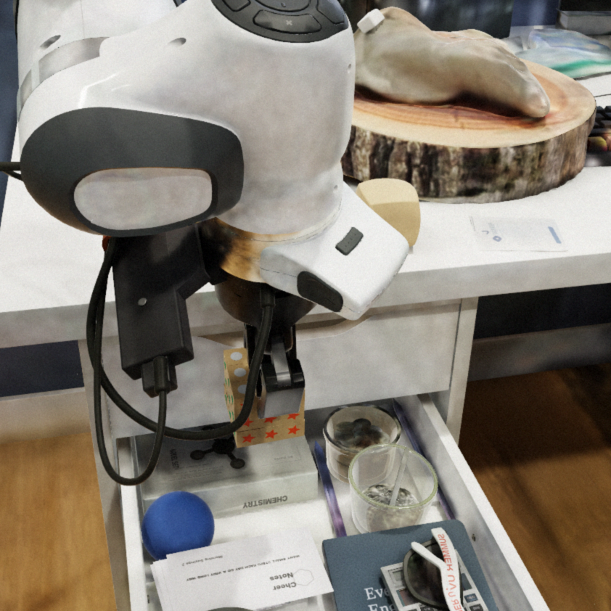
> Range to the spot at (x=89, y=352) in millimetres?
552 millimeters.
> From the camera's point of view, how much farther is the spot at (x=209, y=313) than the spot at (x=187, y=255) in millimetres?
187 millimeters.
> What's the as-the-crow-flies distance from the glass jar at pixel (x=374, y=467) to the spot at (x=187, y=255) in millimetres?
387 millimeters.
